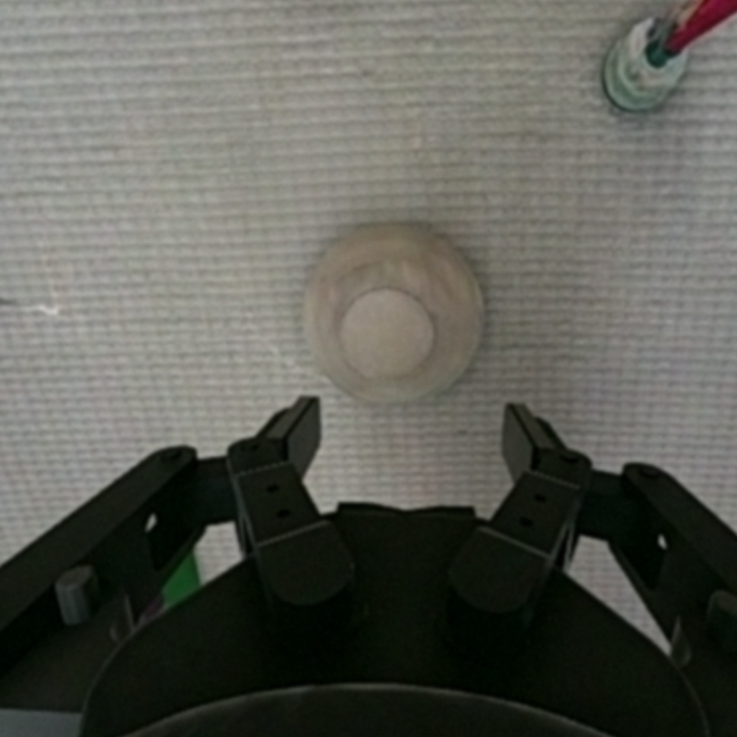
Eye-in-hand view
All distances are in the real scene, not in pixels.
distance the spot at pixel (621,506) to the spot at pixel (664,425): 214 mm
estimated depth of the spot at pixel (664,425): 248 mm
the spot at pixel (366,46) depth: 209 mm
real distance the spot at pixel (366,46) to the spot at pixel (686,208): 210 mm
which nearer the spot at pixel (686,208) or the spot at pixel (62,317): the spot at pixel (686,208)
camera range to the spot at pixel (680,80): 187 mm
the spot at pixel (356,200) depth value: 235 mm
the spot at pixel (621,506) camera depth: 92 mm
